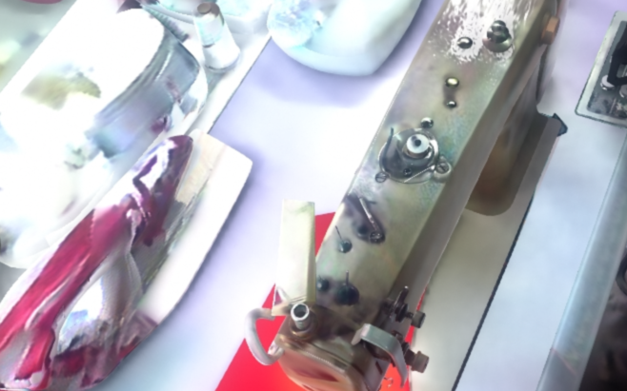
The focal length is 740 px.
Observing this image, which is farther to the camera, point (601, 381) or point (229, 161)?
point (601, 381)

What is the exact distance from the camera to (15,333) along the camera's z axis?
0.85 metres

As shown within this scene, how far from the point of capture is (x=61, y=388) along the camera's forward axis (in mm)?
869

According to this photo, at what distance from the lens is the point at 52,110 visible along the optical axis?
1012mm

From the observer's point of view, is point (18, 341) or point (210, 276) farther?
point (210, 276)

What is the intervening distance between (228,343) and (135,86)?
1.305 ft

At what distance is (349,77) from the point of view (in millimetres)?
1064

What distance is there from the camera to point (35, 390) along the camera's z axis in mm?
849

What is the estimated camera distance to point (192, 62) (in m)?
1.08

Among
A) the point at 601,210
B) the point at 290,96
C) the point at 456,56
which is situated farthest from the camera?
the point at 290,96

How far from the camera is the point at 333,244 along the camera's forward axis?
2.171 feet

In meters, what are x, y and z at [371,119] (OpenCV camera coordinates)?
(0.080, -0.105, 1.022)

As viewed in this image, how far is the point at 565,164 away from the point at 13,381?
28.14 inches

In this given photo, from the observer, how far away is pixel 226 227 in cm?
96.7

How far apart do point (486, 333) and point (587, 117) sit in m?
0.34

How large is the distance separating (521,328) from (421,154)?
0.947ft

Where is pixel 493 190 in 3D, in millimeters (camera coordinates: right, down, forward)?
(226, -6, 928)
